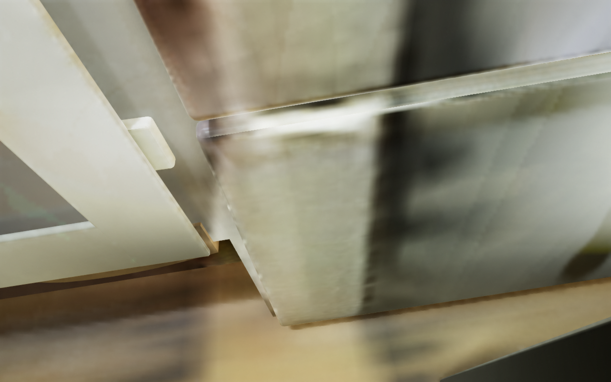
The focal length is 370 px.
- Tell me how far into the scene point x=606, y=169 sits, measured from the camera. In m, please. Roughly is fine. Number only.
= 0.20
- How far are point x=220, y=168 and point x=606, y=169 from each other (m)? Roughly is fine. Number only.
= 0.20
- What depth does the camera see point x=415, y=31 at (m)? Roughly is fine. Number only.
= 0.11
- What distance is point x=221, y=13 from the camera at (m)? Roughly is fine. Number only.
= 0.10
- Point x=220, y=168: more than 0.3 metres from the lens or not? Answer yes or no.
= no
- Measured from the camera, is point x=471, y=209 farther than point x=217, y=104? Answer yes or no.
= yes
